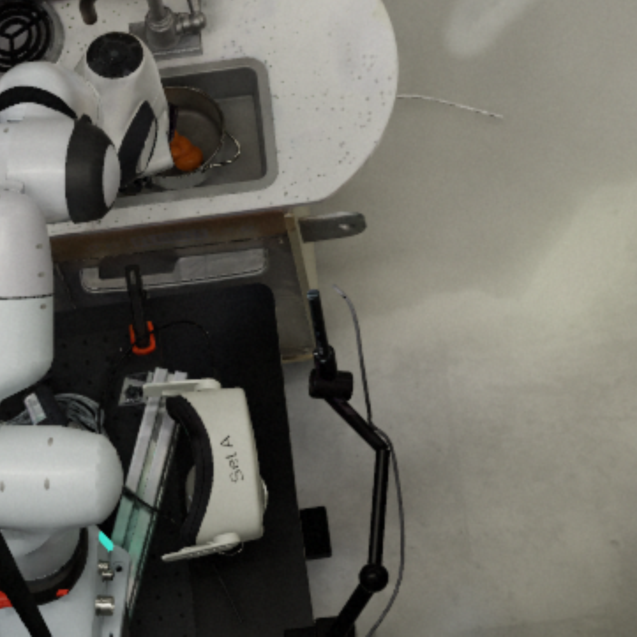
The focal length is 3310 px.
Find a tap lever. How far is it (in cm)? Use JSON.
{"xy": [200, 23], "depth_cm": 421.3}
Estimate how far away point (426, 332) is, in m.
4.67
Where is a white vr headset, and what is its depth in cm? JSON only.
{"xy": [198, 403], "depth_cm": 374.9}
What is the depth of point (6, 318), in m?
3.43
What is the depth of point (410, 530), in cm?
455.9
